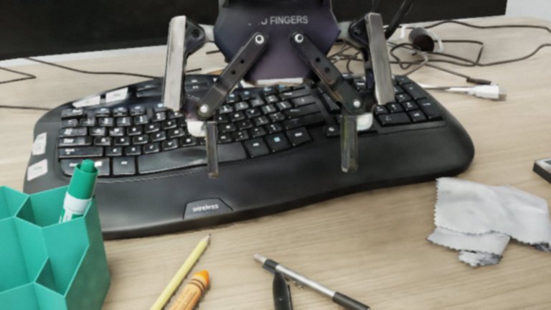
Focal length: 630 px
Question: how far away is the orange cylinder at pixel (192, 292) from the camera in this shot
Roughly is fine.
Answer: 19 inches.

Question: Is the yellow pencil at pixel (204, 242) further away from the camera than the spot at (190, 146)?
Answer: Nope.

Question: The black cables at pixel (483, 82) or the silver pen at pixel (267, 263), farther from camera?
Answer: The black cables.

